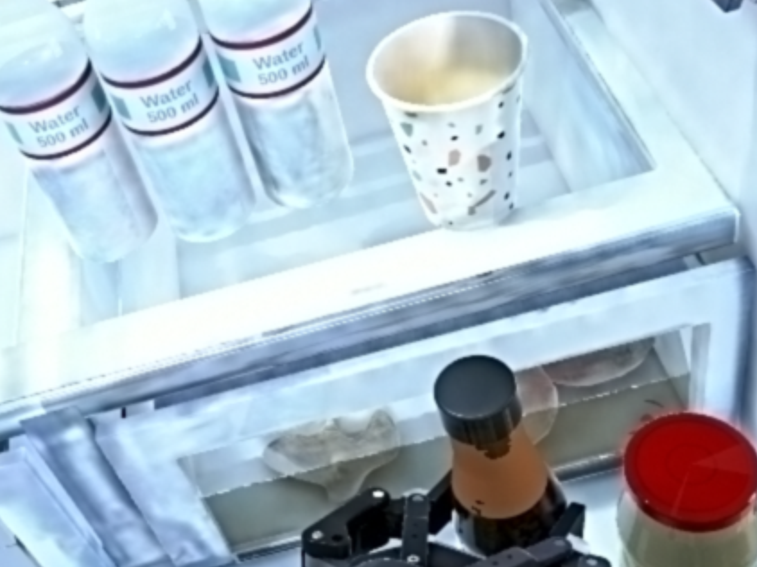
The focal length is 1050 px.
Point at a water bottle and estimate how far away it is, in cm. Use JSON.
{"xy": [293, 135], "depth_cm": 63.4}
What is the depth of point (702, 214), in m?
0.59
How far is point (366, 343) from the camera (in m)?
0.63
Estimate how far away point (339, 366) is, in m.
0.62
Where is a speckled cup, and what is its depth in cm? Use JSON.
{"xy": [460, 169], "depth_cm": 58.5}
